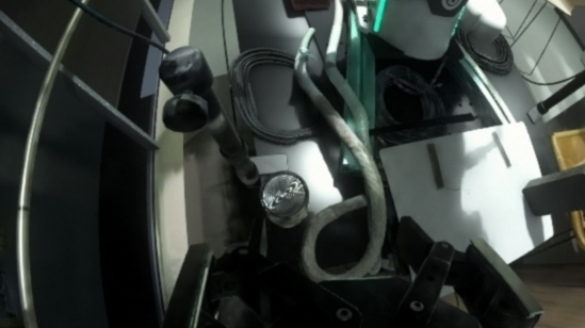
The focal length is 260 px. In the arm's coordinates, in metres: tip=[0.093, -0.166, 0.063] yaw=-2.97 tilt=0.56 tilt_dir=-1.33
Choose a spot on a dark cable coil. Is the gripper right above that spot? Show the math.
Dark cable coil: at (386, 78)
Where the gripper would land: (316, 233)
Error right in the picture ≈ 0.116 m
Error up in the picture ≈ 0.231 m
Picture right, in the arm's axes = (cos(yaw), sin(yaw)) = (cos(-2.97), sin(-2.97)) = (-0.985, -0.171)
Picture up, in the arm's axes = (-sin(yaw), cos(yaw)) = (0.171, -0.985)
Move = error right × picture right + error up × picture up = 0.116 × (-0.985, -0.171) + 0.231 × (0.171, -0.985) = (-0.075, -0.247) m
New position = tip + move = (0.093, -0.166) + (-0.075, -0.247) = (0.018, -0.413) m
Length of the move = √((-0.075)² + (-0.247)²) = 0.258 m
Lined up (within 0.02 m)? 0.258 ≥ 0.02, so no
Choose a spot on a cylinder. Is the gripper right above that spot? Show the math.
Cylinder: at (282, 197)
Where the gripper would land: (316, 233)
Error right in the picture ≈ -0.040 m
Error up in the picture ≈ 0.037 m
Picture right, in the arm's axes = (cos(yaw), sin(yaw)) = (cos(-2.97), sin(-2.97)) = (-0.985, -0.171)
Picture up, in the arm's axes = (-sin(yaw), cos(yaw)) = (0.171, -0.985)
Move = error right × picture right + error up × picture up = -0.040 × (-0.985, -0.171) + 0.037 × (0.171, -0.985) = (0.046, -0.030) m
New position = tip + move = (0.093, -0.166) + (0.046, -0.030) = (0.139, -0.196) m
Length of the move = √(0.046² + (-0.030)²) = 0.055 m
Lined up (within 0.02 m)? 0.055 ≥ 0.02, so no
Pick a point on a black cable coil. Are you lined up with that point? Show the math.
Black cable coil: at (267, 53)
Where the gripper would land: (316, 233)
Error right in the picture ≈ -0.069 m
Error up in the picture ≈ 0.298 m
Picture right, in the arm's axes = (cos(yaw), sin(yaw)) = (cos(-2.97), sin(-2.97)) = (-0.985, -0.171)
Picture up, in the arm's axes = (-sin(yaw), cos(yaw)) = (0.171, -0.985)
Move = error right × picture right + error up × picture up = -0.069 × (-0.985, -0.171) + 0.298 × (0.171, -0.985) = (0.119, -0.282) m
New position = tip + move = (0.093, -0.166) + (0.119, -0.282) = (0.212, -0.448) m
Length of the move = √(0.119² + (-0.282)²) = 0.306 m
Lined up (within 0.02 m)? 0.306 ≥ 0.02, so no
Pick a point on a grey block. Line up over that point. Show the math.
Grey block: at (558, 186)
Where the gripper would land: (316, 233)
Error right in the picture ≈ 0.328 m
Error up in the picture ≈ 0.038 m
Picture right, in the arm's axes = (cos(yaw), sin(yaw)) = (cos(-2.97), sin(-2.97)) = (-0.985, -0.171)
Picture up, in the arm's axes = (-sin(yaw), cos(yaw)) = (0.171, -0.985)
Move = error right × picture right + error up × picture up = 0.328 × (-0.985, -0.171) + 0.038 × (0.171, -0.985) = (-0.317, -0.094) m
New position = tip + move = (0.093, -0.166) + (-0.317, -0.094) = (-0.224, -0.260) m
Length of the move = √((-0.317)² + (-0.094)²) = 0.331 m
Lined up before moving (within 0.02 m)? 0.331 ≥ 0.02, so no
